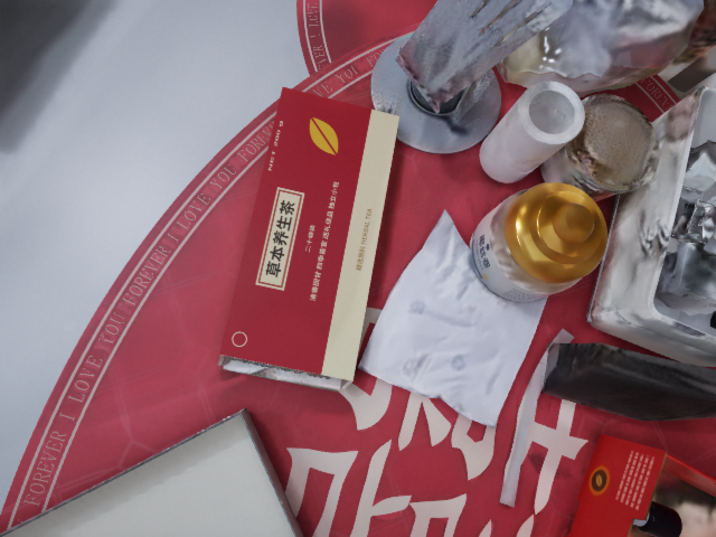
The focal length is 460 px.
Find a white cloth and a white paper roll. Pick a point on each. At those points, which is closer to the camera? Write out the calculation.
White cloth: at (440, 347), depth: about 46.6 cm
White paper roll: at (542, 135), depth: about 41.7 cm
Depths: 41.7 < 46.6
Closer to the camera: white paper roll
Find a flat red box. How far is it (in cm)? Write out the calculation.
Pixel: (292, 310)
Edges: (283, 381), (339, 100)
Apparent span = sqrt((339 - 283)^2 + (381 - 100)^2) = 287 px
Actual span: about 29.3 cm
Distance = focal length * actual span / apparent span = 460 * 29.3 / 287 = 47.0 cm
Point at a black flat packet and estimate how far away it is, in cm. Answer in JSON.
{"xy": [594, 384], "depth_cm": 41.9}
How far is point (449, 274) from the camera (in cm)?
48.0
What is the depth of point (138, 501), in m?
0.409
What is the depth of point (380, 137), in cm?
48.0
